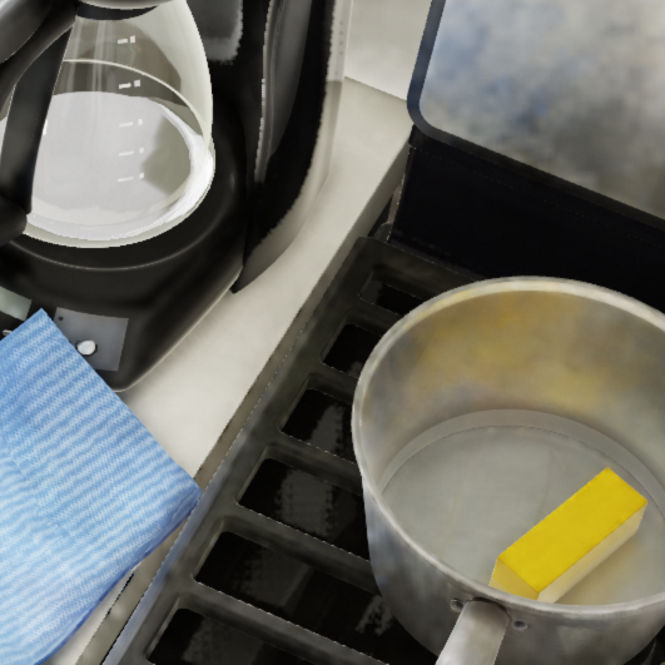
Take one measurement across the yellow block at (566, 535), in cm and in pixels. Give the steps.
True span ~ 3.1 cm
Opposite edges: (549, 514), (590, 563)
Span in pixels = sqrt((590 - 549)**2 + (563 - 514)**2) = 64 px
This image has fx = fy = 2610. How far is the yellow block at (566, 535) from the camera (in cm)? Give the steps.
Distance = focal length * true span / span in pixels = 2610 * 3.1 / 64 = 126.4 cm
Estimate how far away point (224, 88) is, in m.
1.433
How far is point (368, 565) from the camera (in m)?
1.255
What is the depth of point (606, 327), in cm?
127.5
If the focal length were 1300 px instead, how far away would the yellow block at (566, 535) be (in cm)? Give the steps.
Distance = focal length * true span / span in pixels = 1300 * 3.1 / 64 = 63.0 cm
